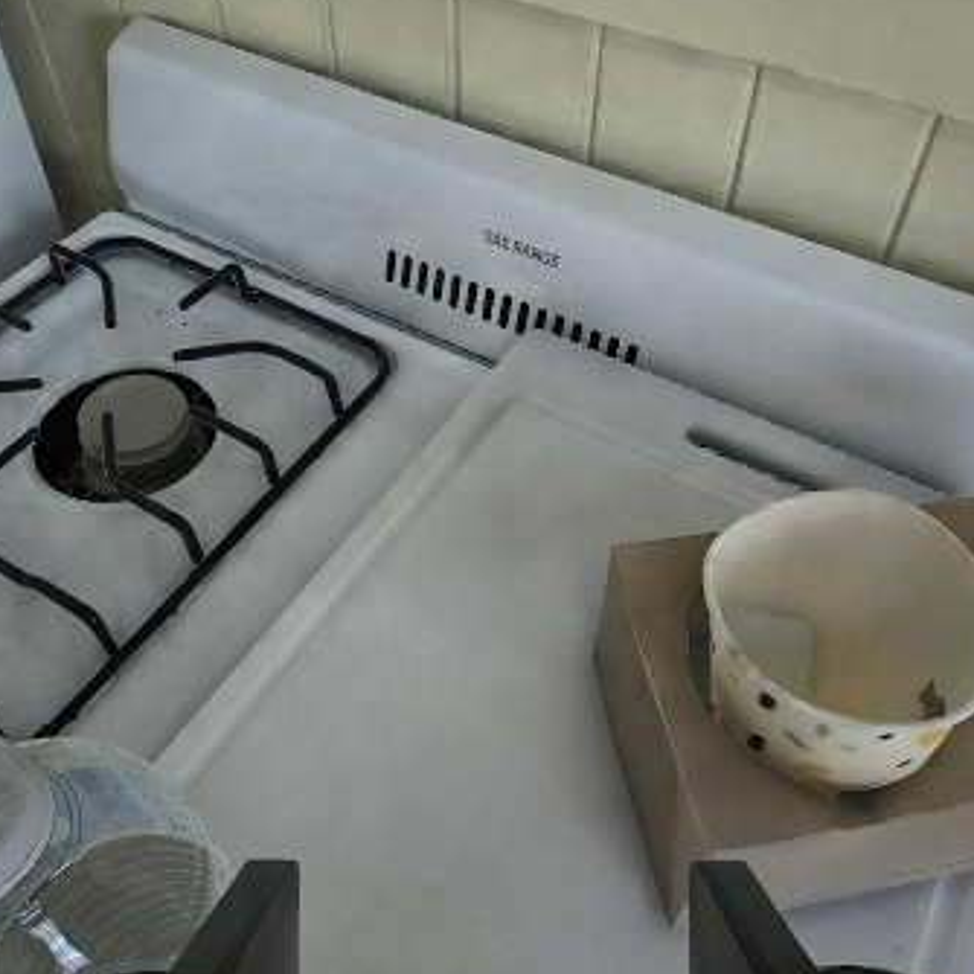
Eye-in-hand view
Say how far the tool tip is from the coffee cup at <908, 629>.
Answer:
It's 9.8 inches.
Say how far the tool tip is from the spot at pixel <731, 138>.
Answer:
It's 17.7 inches.
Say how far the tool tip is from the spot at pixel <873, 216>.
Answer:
It's 17.7 inches.
